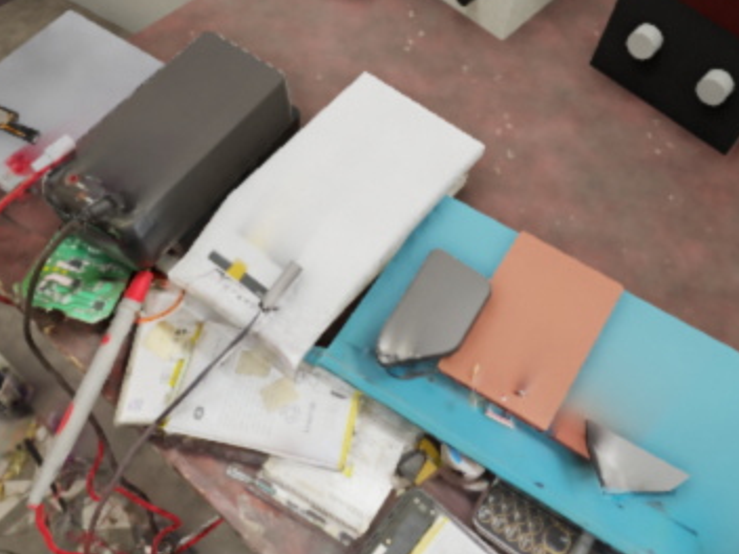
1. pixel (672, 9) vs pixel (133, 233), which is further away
pixel (672, 9)
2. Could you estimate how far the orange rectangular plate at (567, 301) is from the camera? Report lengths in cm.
~42 cm
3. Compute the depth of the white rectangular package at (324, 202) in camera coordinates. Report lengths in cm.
~44 cm
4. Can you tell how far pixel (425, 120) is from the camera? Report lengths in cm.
~47 cm
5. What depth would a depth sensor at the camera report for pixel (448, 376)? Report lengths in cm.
~42 cm
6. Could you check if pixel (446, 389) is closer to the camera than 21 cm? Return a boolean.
false
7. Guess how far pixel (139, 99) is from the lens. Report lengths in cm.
~44 cm
